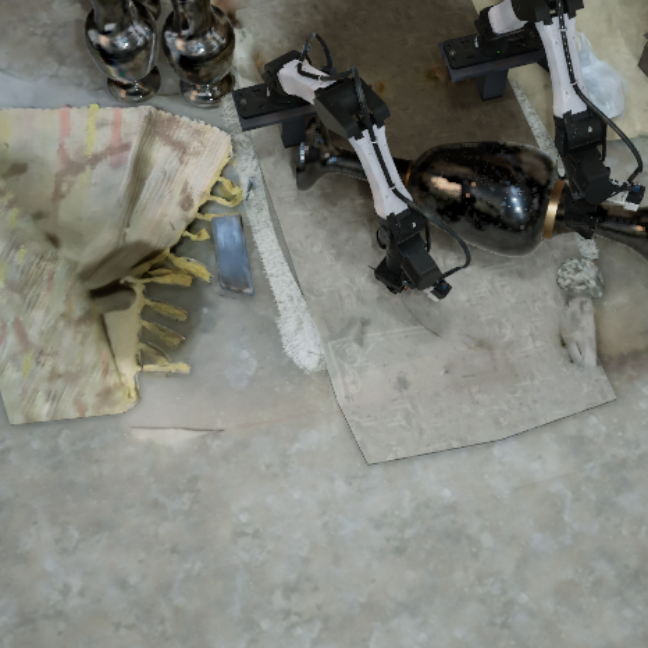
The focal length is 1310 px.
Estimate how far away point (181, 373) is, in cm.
264.7
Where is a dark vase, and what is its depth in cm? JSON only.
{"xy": [125, 31], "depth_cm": 269.0}
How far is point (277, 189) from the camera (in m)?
2.802
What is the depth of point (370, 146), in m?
2.342
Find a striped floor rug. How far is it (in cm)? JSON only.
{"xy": [42, 196], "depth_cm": 279.8}
